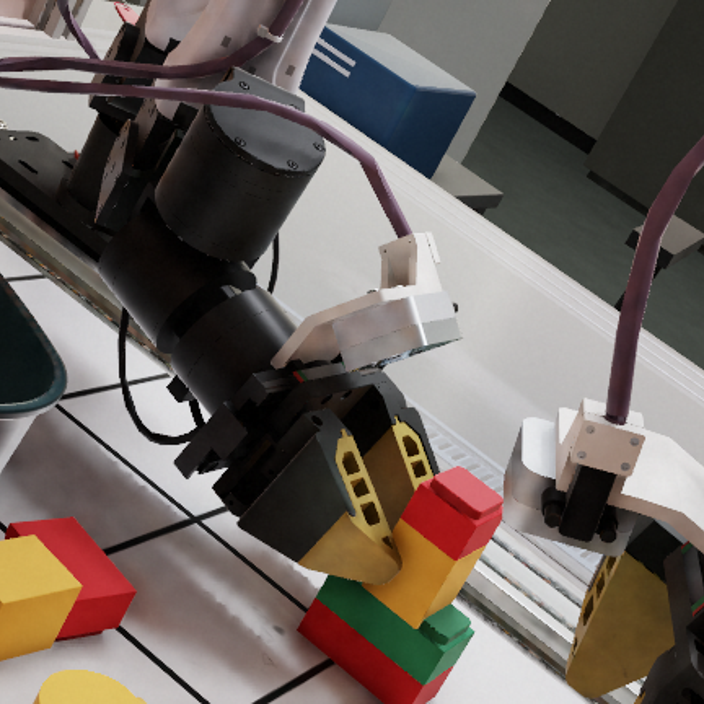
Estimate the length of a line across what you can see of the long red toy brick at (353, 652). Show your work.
Physical size ≈ 6.9 cm
Endpoints: (298, 625), (436, 693)
Size in the image = sqrt((436 - 298)^2 + (693 - 625)^2) = 154 px
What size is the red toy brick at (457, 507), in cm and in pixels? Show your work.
Physical size ≈ 3.6 cm
Endpoints: (431, 542), (479, 480)
Size in the image = sqrt((479 - 431)^2 + (542 - 480)^2) = 78 px
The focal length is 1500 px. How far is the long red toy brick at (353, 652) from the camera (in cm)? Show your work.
Distance = focal length * physical size / size in the image = 1500 * 6.9 / 154 = 67.2 cm
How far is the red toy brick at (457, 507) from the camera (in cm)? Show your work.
Distance = focal length * physical size / size in the image = 1500 * 3.6 / 78 = 69.2 cm
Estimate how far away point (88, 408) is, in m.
0.754
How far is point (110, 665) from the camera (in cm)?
58.9
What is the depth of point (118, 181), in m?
0.712
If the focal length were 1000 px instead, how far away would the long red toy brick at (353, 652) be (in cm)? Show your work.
Distance = focal length * physical size / size in the image = 1000 * 6.9 / 154 = 44.8 cm
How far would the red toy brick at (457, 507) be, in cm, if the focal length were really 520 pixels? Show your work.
Distance = focal length * physical size / size in the image = 520 * 3.6 / 78 = 24.0 cm
